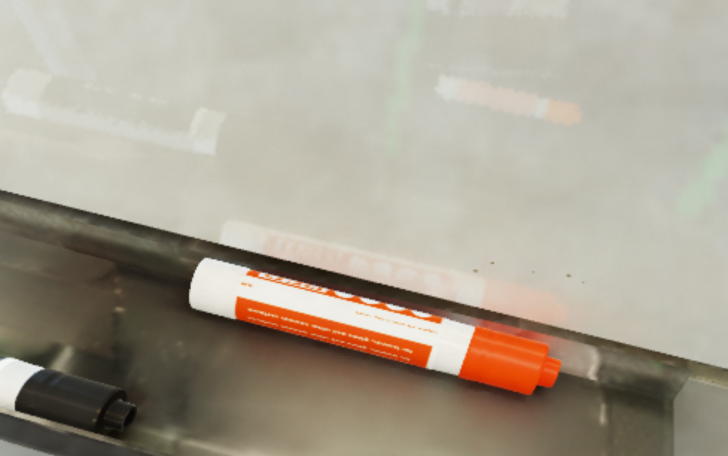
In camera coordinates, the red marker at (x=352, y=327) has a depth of 22cm.
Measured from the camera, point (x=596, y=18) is 15cm away.
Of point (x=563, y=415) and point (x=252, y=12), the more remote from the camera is point (x=563, y=415).
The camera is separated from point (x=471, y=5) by 15cm.
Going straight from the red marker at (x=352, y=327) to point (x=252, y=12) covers 10cm.
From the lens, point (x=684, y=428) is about 23cm away.
